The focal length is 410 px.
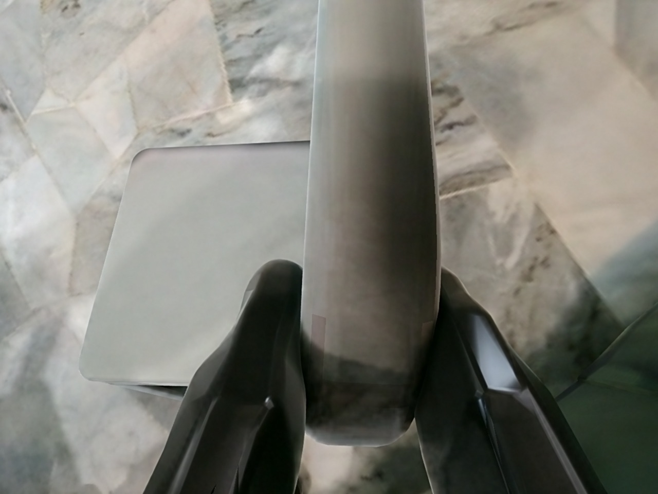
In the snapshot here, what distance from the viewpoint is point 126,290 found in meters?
0.470

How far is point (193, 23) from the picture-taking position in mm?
936

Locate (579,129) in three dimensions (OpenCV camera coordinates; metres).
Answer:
(0.504, -0.235, 0.826)

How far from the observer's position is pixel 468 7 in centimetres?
90.2

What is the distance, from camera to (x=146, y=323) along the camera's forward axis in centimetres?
45.2

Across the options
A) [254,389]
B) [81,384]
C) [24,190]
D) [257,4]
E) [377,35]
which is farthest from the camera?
[257,4]

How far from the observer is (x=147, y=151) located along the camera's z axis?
549 millimetres

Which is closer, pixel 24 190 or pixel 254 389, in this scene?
pixel 254 389

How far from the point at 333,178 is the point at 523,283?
2.593 ft

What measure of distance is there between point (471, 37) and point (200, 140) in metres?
0.623

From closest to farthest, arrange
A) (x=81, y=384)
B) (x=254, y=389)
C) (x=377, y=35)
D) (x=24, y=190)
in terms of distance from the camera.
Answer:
(x=254, y=389) < (x=377, y=35) < (x=81, y=384) < (x=24, y=190)

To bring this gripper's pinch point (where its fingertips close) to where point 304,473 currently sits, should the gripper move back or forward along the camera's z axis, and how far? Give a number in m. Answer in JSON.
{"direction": "forward", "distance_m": 0.613}

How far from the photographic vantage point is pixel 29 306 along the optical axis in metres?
0.813

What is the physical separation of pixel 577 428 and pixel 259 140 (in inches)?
29.04

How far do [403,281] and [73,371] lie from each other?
90.0 centimetres

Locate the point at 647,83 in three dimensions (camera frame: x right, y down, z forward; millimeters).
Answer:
(651, -334, 840)

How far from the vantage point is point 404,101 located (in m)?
0.076

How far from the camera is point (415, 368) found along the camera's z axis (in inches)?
2.72

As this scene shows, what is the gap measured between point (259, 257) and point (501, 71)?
0.705m

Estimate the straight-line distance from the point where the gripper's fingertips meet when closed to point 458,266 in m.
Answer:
0.717

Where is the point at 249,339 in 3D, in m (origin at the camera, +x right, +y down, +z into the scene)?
(-0.013, 0.015, 0.065)

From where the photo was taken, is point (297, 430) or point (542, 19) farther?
point (542, 19)

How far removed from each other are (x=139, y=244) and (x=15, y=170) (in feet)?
2.005

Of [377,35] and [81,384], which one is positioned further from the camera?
[81,384]

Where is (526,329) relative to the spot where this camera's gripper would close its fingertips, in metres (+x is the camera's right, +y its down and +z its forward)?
(0.353, 0.143, 0.643)

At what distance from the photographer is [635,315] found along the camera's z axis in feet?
2.438

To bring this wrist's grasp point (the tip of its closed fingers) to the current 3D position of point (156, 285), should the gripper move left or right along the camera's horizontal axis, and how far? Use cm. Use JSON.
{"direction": "left", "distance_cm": 20.3}
